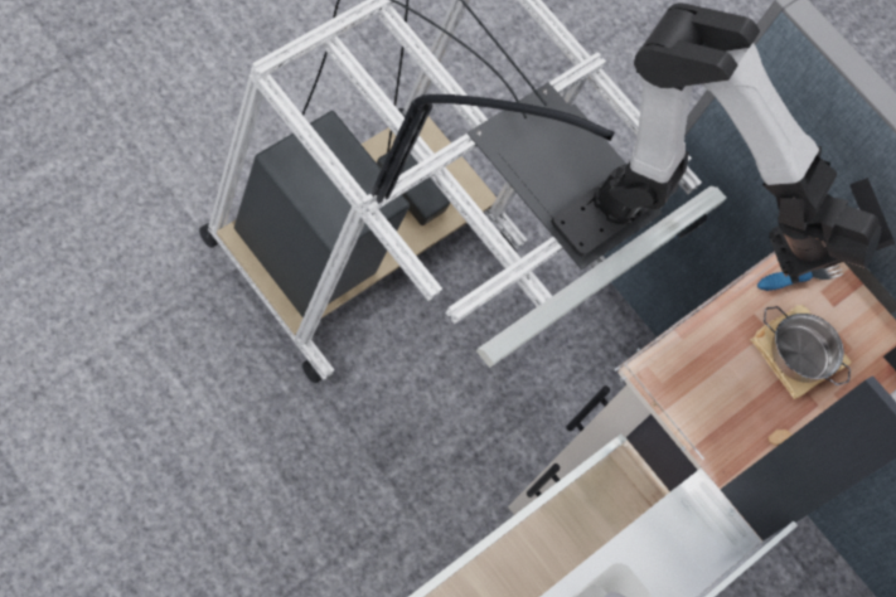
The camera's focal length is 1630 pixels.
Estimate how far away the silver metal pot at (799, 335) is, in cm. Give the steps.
Actual span ≈ 10.0 cm
Edge pixels: (772, 353), (840, 336)
Apparent span = √((840 - 772)² + (353 - 336)²) = 70 px
Distance from the camera = focal length · actual span / apparent span = 1630 · 10.0 / 70 = 232.9 cm
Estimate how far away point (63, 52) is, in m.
2.963
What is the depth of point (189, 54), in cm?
301.2
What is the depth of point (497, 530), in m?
2.192
